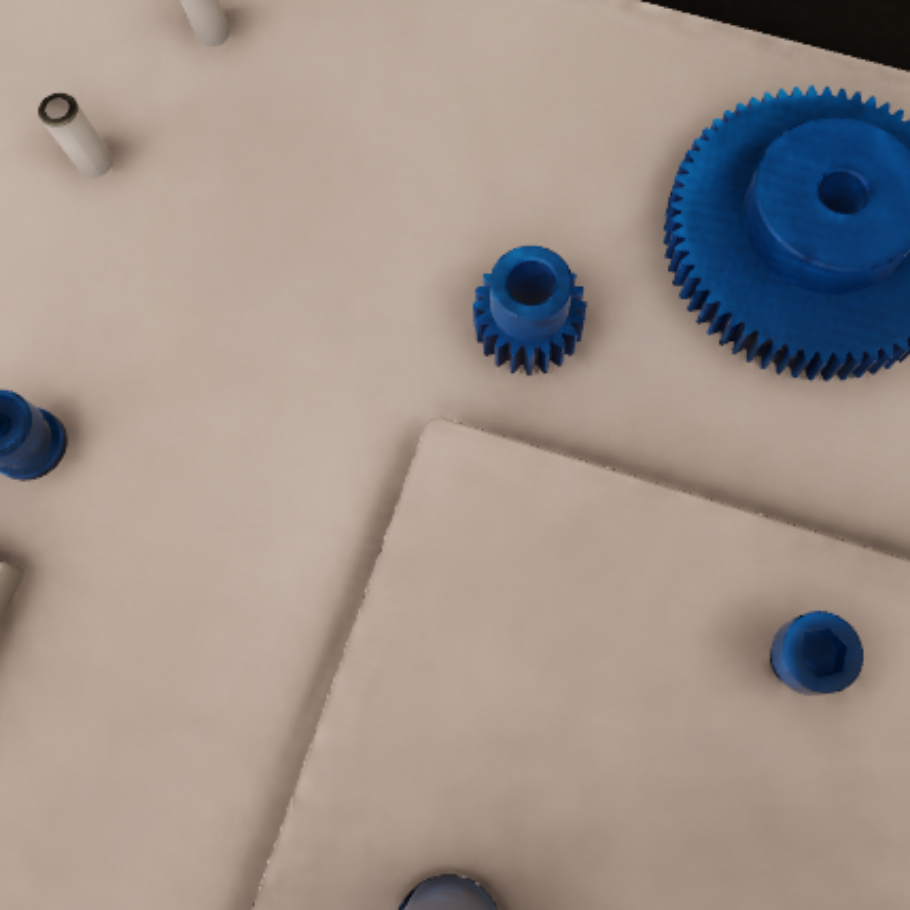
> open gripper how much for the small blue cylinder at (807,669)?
1.4 centimetres
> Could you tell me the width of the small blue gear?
2.1 centimetres
